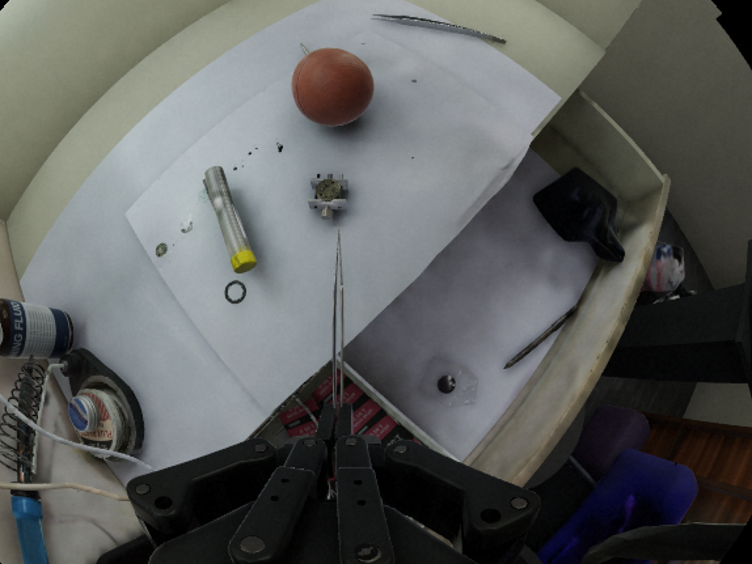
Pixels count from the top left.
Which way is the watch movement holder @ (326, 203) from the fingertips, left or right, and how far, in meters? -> Left by 0.012 m.
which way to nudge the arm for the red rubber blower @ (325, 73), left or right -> Left.
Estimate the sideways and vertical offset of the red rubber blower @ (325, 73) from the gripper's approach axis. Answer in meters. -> Left by 0.012 m and up by 0.207 m.
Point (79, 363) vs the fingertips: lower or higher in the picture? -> Higher.
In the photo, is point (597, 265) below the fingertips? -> No.
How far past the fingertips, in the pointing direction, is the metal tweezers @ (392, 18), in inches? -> 4.8 in.
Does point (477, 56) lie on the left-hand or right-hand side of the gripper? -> Right.
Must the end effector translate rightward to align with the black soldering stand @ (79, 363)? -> No.
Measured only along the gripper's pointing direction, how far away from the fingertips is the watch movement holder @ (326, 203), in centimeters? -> 5.8 cm.
